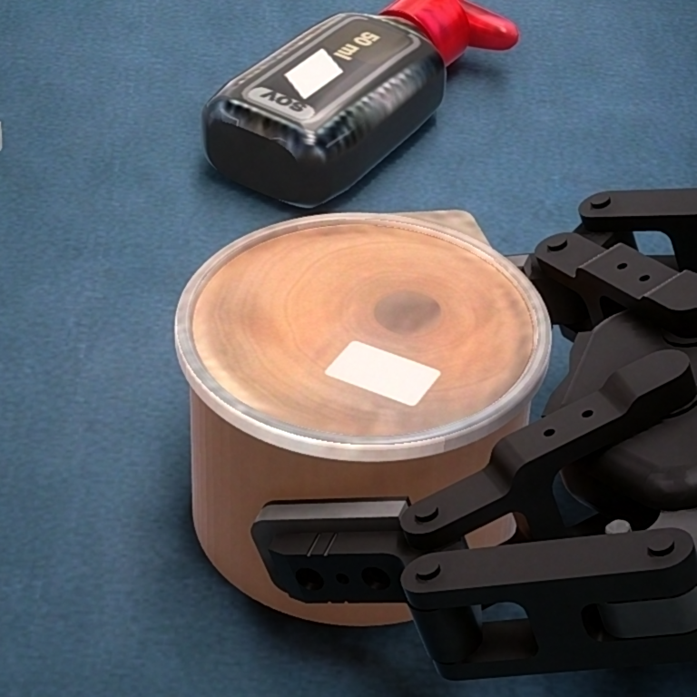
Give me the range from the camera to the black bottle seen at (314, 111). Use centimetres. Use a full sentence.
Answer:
Seen from the camera, the black bottle seen at (314, 111) lies at a depth of 58.4 centimetres.
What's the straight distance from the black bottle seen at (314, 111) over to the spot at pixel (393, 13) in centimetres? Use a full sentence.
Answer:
In the real scene, the black bottle seen at (314, 111) and the spot at pixel (393, 13) are separated by 6.5 centimetres, point to point.
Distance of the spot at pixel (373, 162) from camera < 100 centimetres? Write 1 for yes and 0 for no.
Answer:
1
